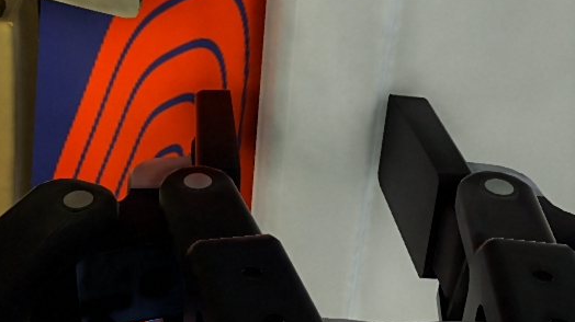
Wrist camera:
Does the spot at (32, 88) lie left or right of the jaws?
left
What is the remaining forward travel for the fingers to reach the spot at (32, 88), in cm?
about 3.1 centimetres
